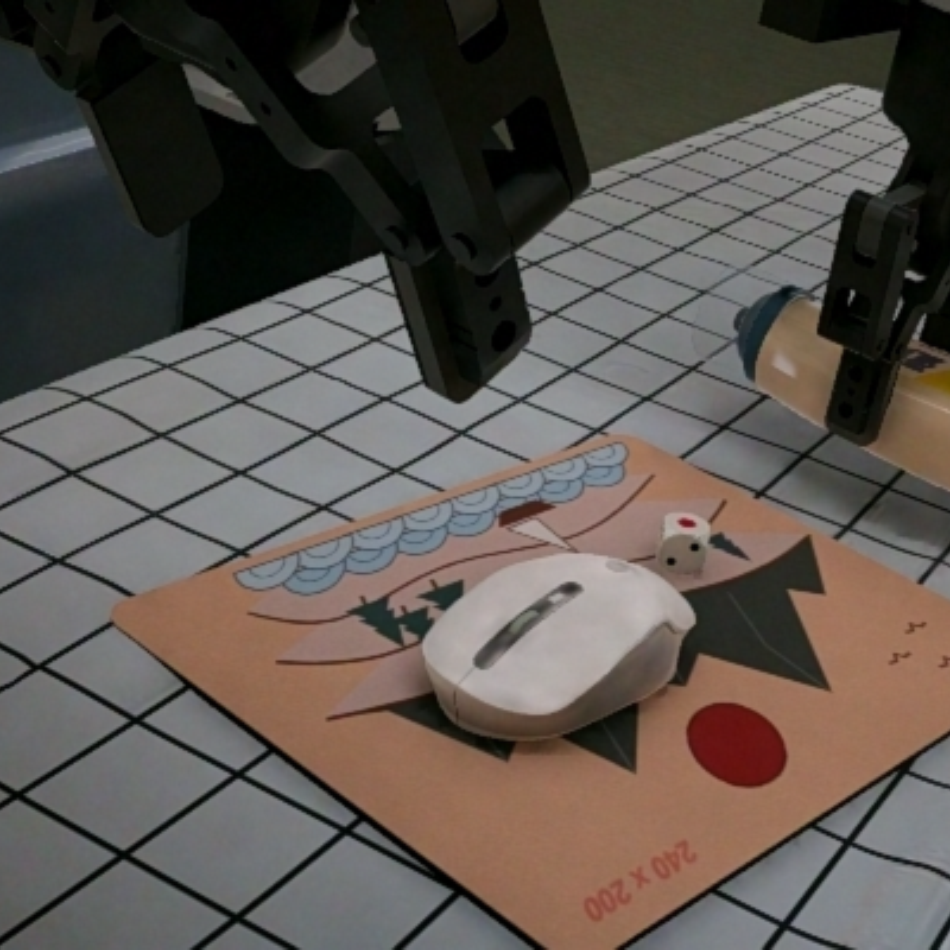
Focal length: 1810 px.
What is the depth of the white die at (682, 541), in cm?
67.5
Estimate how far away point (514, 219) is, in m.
0.292
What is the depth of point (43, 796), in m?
0.497
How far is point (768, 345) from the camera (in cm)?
74.2
